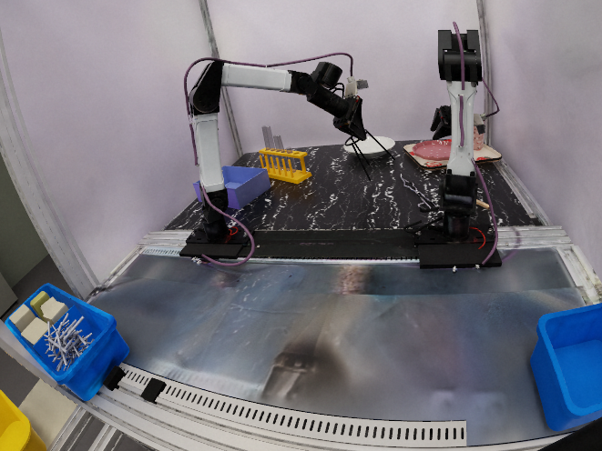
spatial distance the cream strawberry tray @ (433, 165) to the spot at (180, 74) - 1036 millimeters
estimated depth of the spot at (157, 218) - 1028 millimeters
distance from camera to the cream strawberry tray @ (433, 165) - 1030 millimeters
